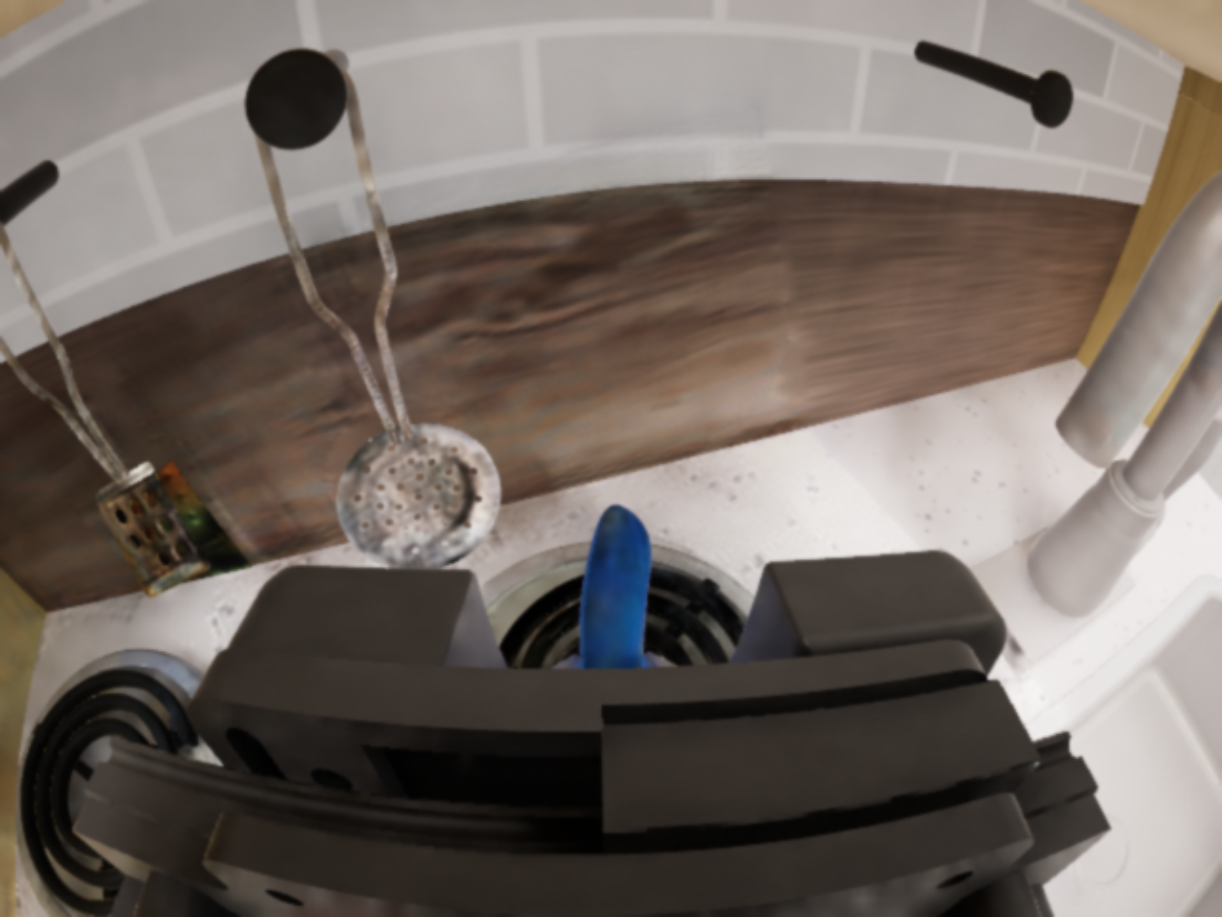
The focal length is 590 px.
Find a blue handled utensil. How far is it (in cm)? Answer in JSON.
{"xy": [631, 562], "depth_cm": 16.2}
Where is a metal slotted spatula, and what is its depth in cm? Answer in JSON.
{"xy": [123, 491], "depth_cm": 13.7}
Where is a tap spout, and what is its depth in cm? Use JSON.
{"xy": [1167, 308], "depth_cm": 8.2}
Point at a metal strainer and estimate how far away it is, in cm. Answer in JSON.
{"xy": [424, 556], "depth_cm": 16.8}
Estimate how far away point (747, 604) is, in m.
0.21
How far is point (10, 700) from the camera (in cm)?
15.8
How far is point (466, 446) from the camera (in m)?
0.16
